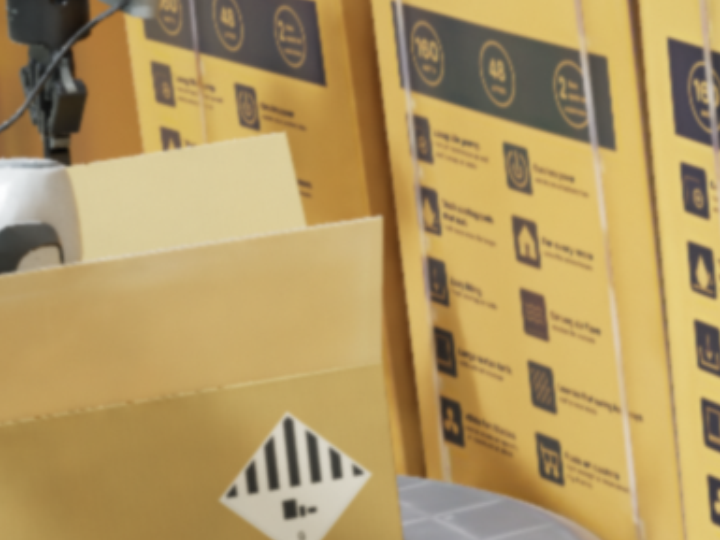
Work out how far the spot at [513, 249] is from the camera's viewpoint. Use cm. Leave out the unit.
457

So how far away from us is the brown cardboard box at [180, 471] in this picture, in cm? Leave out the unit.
424

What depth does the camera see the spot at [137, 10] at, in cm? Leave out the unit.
447

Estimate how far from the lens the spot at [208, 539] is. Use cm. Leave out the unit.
426

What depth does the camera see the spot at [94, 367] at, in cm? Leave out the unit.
419

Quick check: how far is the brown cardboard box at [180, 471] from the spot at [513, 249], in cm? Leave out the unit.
48

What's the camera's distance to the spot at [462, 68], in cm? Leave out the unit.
457

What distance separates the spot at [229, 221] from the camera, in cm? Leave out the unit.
452

